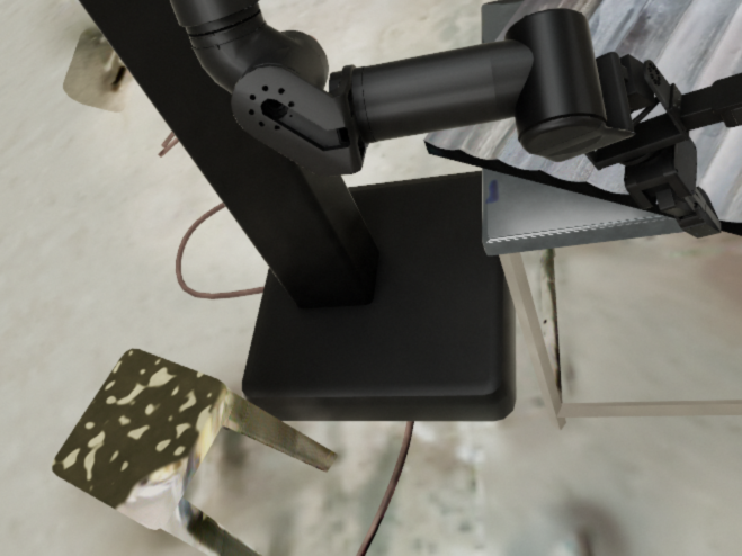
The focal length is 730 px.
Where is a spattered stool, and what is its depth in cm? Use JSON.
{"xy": [127, 433], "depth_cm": 131.8}
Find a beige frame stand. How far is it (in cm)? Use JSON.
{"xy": [543, 353], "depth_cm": 124.5}
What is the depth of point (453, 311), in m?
1.46
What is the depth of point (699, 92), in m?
0.71
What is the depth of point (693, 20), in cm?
100.8
